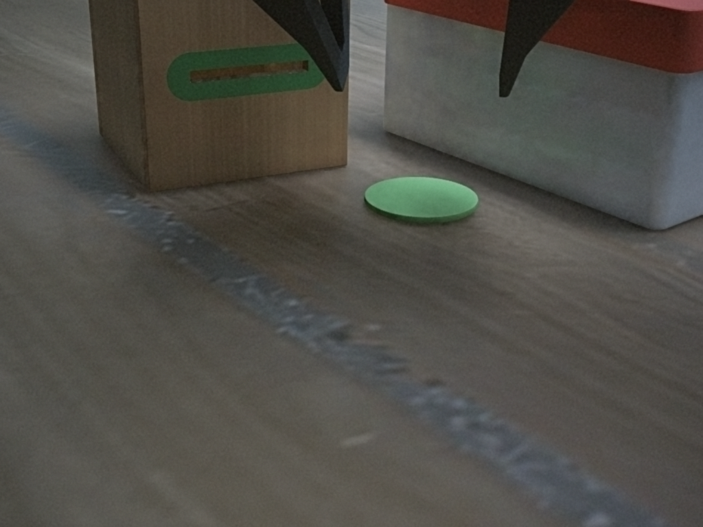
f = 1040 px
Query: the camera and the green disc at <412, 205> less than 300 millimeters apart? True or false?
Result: False
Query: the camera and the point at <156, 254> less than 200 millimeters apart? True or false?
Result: False
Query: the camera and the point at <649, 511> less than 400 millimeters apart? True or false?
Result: True
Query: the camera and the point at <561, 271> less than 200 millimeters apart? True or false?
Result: False
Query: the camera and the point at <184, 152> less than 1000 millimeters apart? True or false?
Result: True
